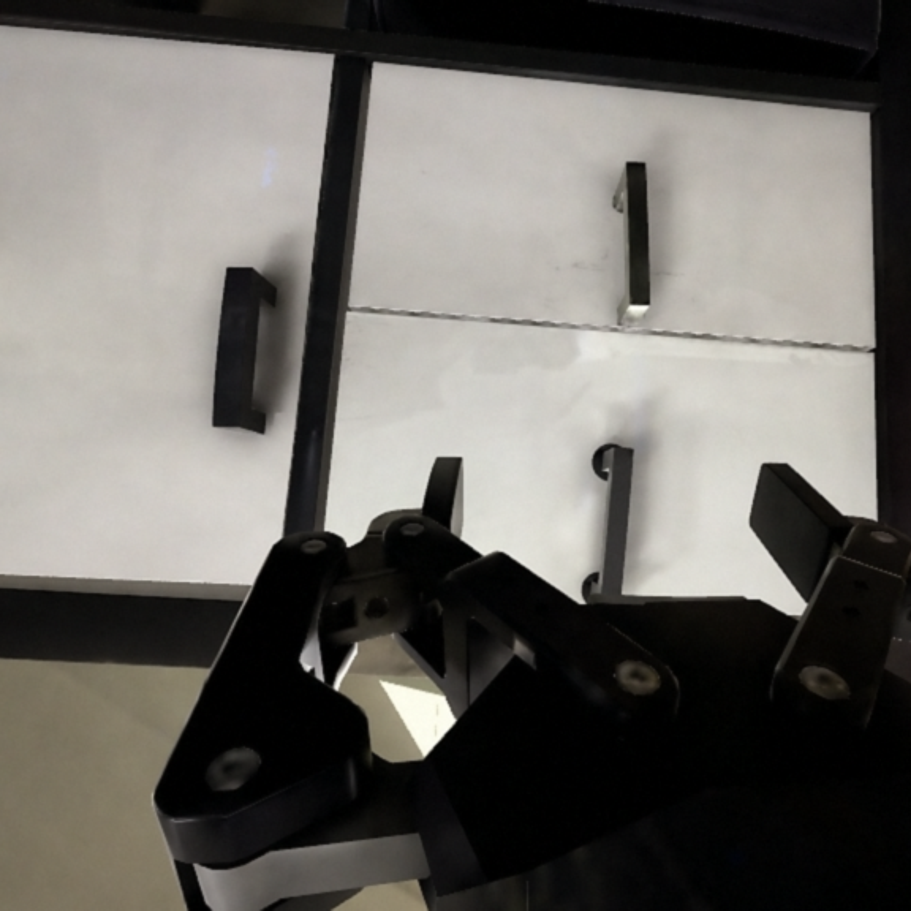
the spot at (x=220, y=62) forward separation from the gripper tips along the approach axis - 26.3 cm
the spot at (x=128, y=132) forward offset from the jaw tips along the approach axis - 23.7 cm
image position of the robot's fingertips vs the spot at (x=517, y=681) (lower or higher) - higher
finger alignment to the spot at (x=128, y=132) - 25.7 cm to the left, 11.8 cm up
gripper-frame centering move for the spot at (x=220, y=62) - 20.5 cm to the left, 15.9 cm up
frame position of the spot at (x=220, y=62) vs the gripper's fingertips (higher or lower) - higher
